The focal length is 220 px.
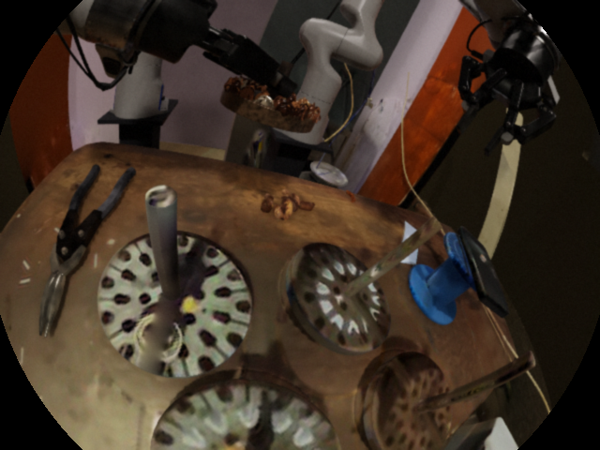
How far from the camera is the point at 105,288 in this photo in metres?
0.128

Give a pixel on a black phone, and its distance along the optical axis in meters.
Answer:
(497, 298), 0.200 meters

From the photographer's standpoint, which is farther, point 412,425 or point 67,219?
point 67,219

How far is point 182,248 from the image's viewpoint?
194 mm

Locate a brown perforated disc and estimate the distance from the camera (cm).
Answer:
(424, 400), 15.0 cm

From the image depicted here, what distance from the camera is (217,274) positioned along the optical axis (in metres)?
0.192

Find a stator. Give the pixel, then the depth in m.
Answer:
[261,107], 0.181 m

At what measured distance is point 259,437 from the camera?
0.333 ft

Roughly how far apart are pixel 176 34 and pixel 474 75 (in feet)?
1.076

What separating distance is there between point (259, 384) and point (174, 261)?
115 mm

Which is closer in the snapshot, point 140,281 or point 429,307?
point 140,281

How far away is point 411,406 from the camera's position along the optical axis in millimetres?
150

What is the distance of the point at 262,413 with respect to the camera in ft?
0.386

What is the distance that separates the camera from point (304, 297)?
0.192m

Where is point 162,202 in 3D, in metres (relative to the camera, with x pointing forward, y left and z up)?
(0.087, 0.065, 0.011)

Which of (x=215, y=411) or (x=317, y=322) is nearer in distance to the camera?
(x=215, y=411)

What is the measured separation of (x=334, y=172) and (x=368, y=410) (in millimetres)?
1119

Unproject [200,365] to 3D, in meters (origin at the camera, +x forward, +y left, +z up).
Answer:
(0.128, 0.076, -0.107)

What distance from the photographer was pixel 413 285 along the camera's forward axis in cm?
32.9

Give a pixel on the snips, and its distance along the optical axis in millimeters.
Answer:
[71,247], 143 millimeters

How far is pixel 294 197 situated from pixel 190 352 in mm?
295

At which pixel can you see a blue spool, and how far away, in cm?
(437, 283), 31.1 cm
